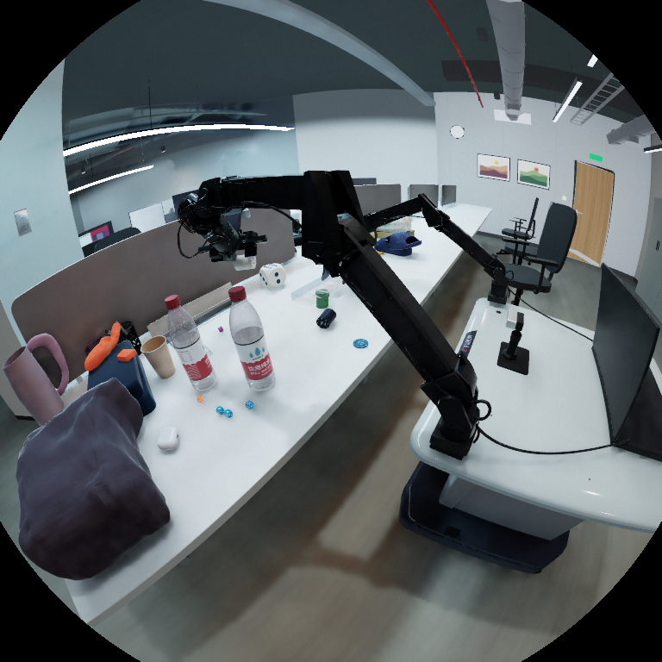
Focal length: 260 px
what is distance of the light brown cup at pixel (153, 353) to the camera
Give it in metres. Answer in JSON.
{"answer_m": 0.529}
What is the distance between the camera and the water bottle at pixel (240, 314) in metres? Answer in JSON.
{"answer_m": 0.440}
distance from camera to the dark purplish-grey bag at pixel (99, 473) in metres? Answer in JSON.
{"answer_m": 0.198}
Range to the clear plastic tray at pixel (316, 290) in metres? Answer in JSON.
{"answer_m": 0.800}
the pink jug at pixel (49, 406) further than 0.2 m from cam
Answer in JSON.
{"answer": true}
